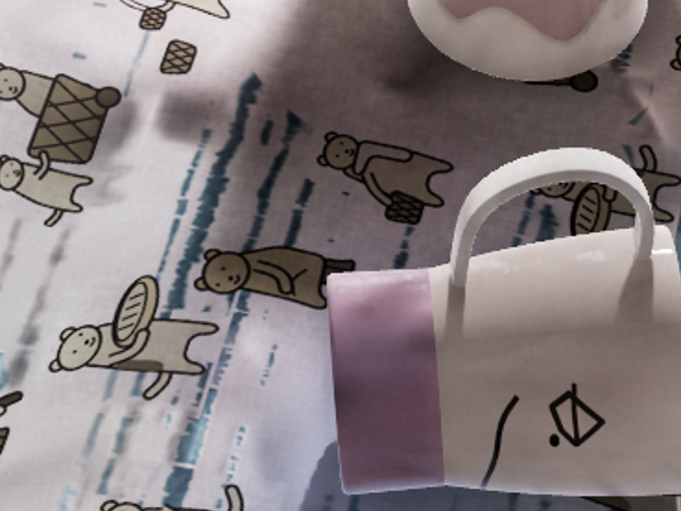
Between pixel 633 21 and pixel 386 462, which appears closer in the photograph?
pixel 386 462

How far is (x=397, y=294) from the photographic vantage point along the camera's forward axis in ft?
2.783

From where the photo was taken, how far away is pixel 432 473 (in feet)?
2.790

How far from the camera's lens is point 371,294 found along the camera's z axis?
2.784ft

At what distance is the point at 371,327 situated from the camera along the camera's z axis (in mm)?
840

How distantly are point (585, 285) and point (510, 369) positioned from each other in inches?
1.31

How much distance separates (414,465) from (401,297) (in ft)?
0.161

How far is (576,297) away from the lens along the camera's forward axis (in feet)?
2.740

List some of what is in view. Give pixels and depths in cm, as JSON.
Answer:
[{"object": "cream mug", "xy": [489, 392], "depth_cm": 83.3}]

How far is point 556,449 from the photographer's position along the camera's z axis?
837 millimetres

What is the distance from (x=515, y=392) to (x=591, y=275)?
41mm

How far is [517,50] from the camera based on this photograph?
98.4 cm

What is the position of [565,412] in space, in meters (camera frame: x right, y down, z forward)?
(0.064, 0.045, 0.831)

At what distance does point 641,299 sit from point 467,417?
6.0cm

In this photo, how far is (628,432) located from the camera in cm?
83.3

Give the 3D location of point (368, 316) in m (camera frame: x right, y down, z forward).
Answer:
(0.008, 0.018, 0.842)

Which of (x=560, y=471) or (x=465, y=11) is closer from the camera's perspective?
(x=560, y=471)
